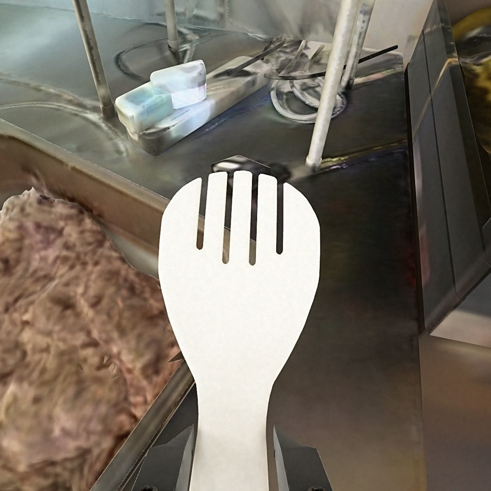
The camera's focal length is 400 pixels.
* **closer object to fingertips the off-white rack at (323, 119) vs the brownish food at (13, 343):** the brownish food
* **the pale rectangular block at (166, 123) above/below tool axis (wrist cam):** up 22.9 centimeters
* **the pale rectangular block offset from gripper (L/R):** left 8.1 centimeters
